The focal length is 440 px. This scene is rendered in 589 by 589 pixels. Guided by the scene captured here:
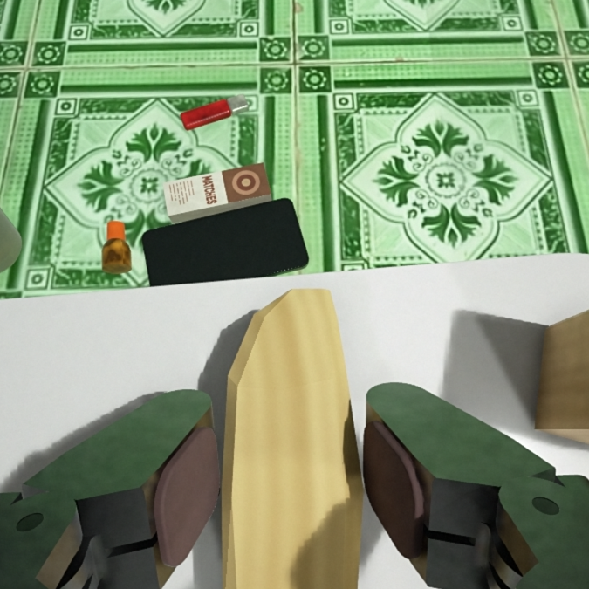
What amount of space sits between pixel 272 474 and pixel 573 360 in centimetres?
12.3

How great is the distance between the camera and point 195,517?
12.2 cm

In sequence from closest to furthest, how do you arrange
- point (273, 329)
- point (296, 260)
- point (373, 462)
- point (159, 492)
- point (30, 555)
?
point (30, 555) → point (159, 492) → point (373, 462) → point (273, 329) → point (296, 260)

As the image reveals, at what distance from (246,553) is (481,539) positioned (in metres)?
0.067

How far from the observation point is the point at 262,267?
582 mm

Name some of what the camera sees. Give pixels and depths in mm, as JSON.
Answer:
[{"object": "small red rectangular stick", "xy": [210, 113], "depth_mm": 653}, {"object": "small orange-capped brown bottle", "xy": [119, 253], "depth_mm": 566}, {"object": "small rectangular box", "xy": [221, 194], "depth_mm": 602}]

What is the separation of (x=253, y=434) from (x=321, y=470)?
24 millimetres

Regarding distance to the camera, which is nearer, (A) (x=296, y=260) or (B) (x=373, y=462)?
(B) (x=373, y=462)

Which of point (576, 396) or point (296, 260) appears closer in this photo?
point (576, 396)

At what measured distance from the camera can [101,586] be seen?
105 mm

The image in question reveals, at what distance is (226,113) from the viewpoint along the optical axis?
656 millimetres

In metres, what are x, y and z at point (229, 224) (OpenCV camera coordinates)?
(-0.090, -0.096, 0.601)

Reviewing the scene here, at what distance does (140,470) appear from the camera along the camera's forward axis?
10.6 centimetres

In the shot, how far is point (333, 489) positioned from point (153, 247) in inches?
20.38

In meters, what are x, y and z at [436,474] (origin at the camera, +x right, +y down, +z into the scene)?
(0.033, 0.042, 0.102)

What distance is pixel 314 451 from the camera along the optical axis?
135 mm

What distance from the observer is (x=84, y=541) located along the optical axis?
99 millimetres

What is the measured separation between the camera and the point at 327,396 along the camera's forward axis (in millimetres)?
140
